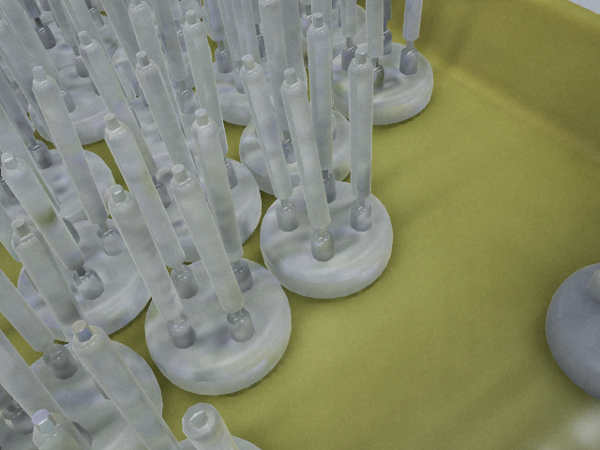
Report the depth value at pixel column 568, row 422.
~0.134 m.
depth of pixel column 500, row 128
~0.195 m.
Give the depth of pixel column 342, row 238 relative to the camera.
~0.159 m.
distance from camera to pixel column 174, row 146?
~0.143 m.
